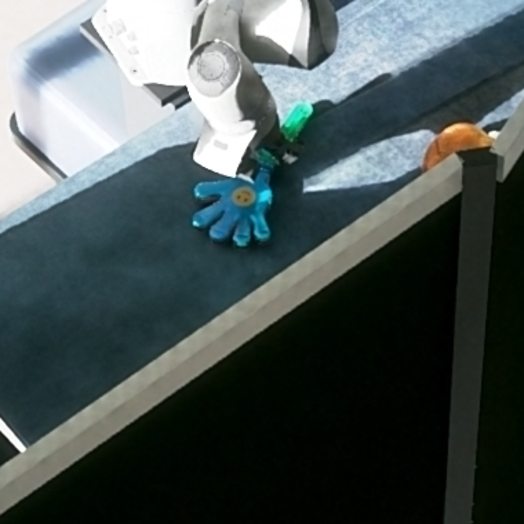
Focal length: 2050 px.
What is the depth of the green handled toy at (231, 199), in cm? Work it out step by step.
True size ≈ 10.6 cm
Edges: (195, 196), (271, 203)
Size in the image = √((271 - 195)² + (203 - 196)²) = 76 px
Depth = focal length × true size / size in the image = 2050 × 10.6 / 76 = 285.9 cm
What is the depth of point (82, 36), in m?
3.543
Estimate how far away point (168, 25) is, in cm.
291.0
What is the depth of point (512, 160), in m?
1.525
